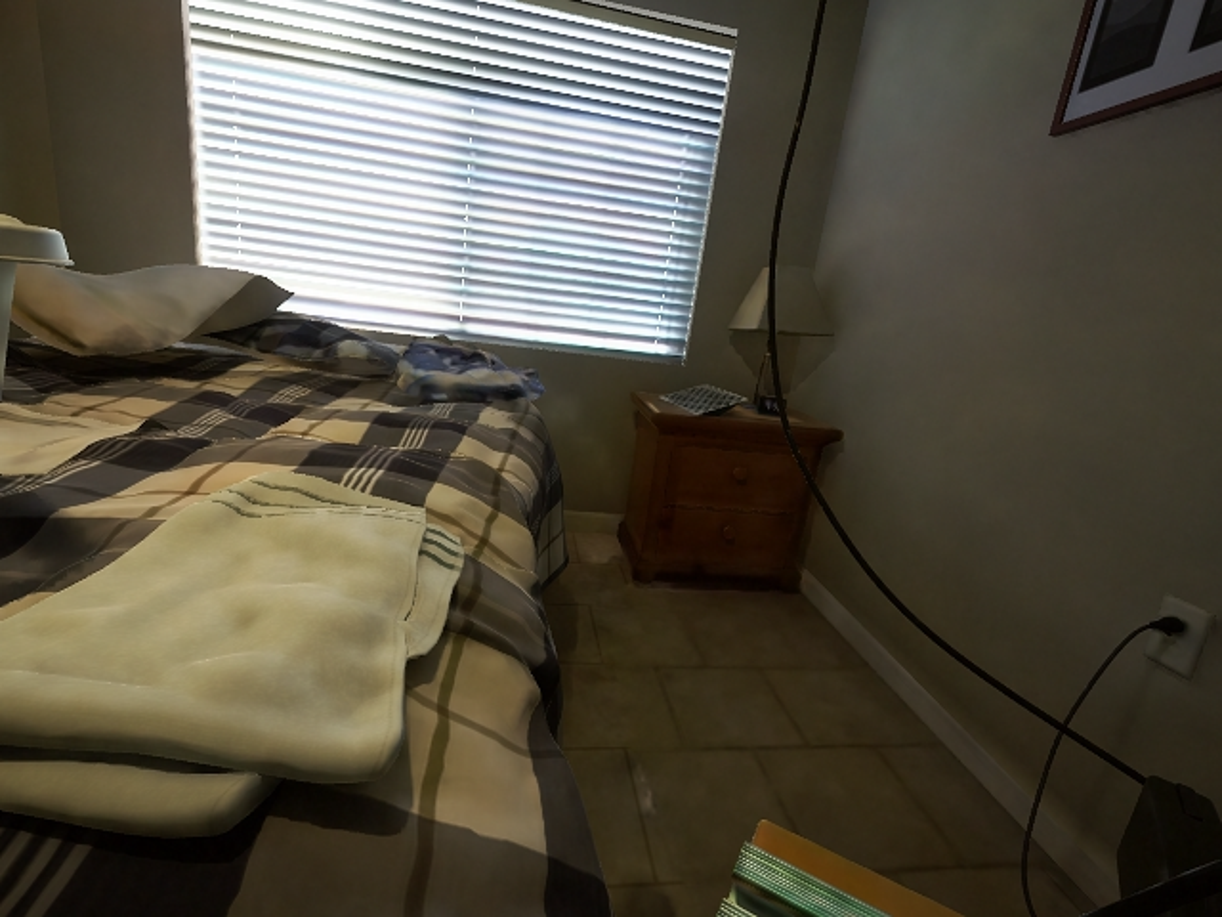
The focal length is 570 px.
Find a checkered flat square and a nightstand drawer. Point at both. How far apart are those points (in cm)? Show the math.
Checkered flat square: pixel (707, 396), depth ≈ 202.8 cm
Nightstand drawer: pixel (707, 478), depth ≈ 194.7 cm
Gap in the image plane ≈ 28.7 cm
Depth gap = 202.8 - 194.7 = 8.1 cm
Straight-line distance = sqrt(gap in the image plane^2 + depth gap^2) = sqrt(28.7^2 + 8.1^2) = 29.8 cm
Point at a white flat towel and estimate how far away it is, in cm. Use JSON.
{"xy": [39, 453], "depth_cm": 64.8}
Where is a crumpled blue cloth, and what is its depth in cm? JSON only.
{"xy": [484, 375], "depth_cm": 136.2}
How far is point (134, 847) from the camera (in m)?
0.24
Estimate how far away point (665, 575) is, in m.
2.01
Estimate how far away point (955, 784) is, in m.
1.29
